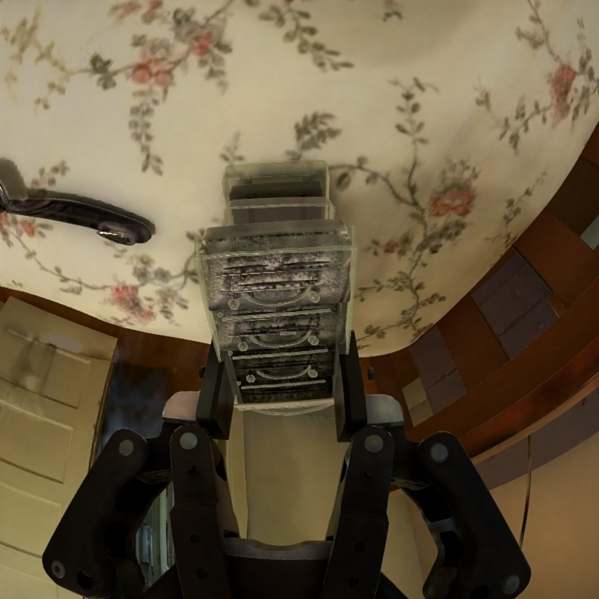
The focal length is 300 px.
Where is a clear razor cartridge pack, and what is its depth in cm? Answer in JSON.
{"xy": [286, 366], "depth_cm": 10.3}
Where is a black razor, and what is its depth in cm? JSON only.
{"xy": [72, 209], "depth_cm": 11.8}
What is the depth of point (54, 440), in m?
0.855
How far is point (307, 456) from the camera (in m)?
1.648
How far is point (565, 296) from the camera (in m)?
0.164
